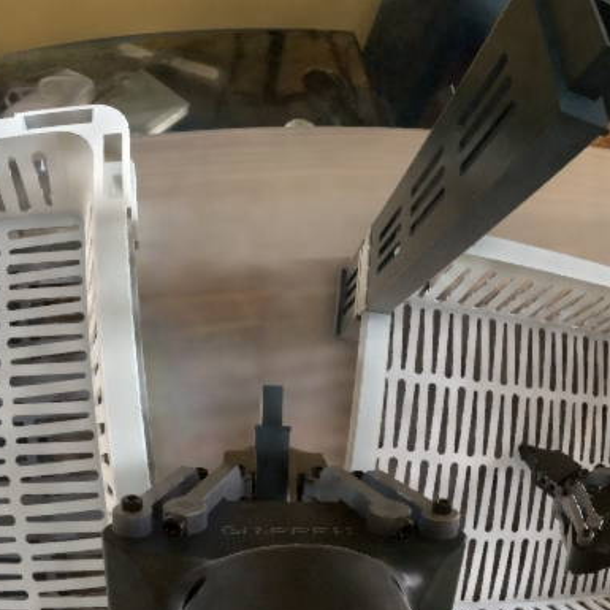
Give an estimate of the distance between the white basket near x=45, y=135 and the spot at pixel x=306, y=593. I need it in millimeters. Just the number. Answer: 261
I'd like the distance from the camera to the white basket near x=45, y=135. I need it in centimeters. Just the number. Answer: 23.6
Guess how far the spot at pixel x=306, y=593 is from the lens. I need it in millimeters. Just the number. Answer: 68
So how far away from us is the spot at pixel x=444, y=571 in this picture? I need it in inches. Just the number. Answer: 4.1
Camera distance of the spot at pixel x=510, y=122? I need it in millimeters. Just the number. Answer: 126
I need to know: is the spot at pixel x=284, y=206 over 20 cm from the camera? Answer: yes
